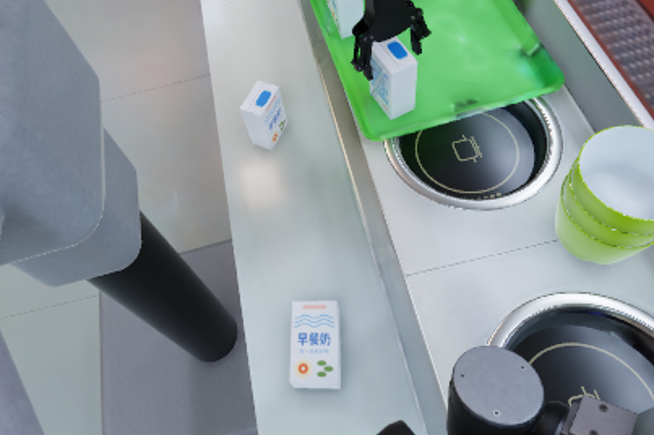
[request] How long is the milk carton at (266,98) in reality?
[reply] 4.7 inches.
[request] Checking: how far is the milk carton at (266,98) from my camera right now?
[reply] 33.6 inches.
